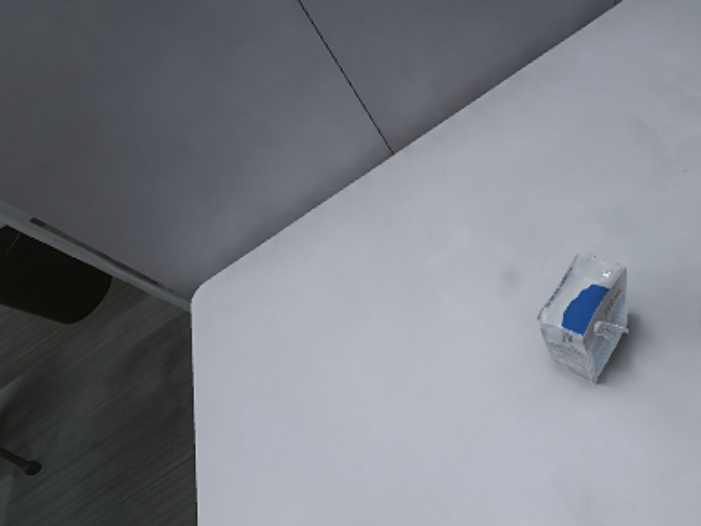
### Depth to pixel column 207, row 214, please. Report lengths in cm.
62.1 centimetres

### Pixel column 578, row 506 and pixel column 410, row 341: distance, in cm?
21.7 centimetres

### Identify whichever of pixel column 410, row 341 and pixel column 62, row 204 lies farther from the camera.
Pixel column 62, row 204

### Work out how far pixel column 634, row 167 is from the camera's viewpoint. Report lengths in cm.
37.8 centimetres

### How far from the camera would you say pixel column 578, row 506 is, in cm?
26.6 centimetres

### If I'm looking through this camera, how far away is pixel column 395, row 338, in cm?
44.1 centimetres

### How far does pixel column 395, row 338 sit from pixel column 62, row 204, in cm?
43.1 centimetres

